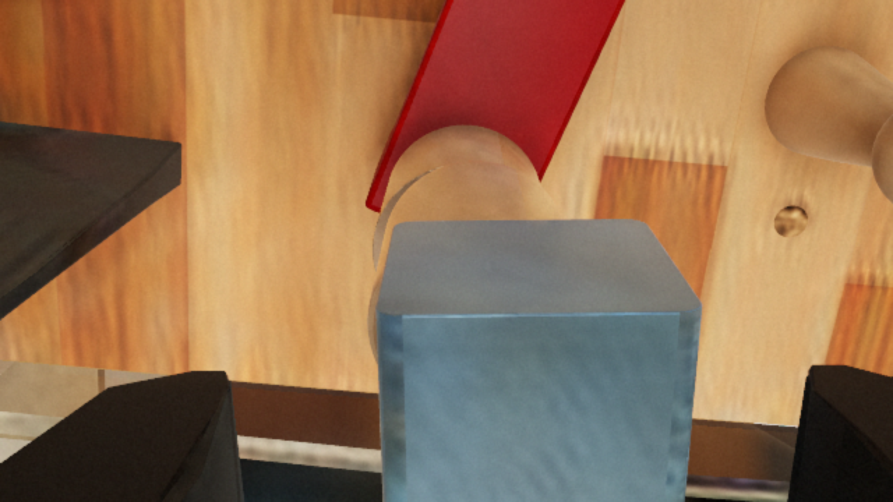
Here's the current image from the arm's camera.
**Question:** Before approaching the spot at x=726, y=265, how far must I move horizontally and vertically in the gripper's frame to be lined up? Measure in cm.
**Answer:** To center the spot at x=726, y=265 on the tool axis, the gripper moves 5.8 centimeters to the right and 2.3 centimeters down.

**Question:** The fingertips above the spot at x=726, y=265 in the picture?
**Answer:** Nope.

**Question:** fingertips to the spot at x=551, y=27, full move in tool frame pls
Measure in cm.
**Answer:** It's 1.2 centimeters to the right, 3.3 centimeters up and 8.9 centimeters forward.

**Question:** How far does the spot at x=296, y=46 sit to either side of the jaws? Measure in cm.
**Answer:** I'd say 3.9 centimeters to the left.

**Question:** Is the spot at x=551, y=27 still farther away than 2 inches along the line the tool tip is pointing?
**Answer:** yep

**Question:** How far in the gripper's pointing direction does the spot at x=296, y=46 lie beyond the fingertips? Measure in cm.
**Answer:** 11.9 centimeters forward.

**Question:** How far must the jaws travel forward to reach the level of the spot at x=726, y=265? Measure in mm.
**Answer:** Approx. 118 millimeters.

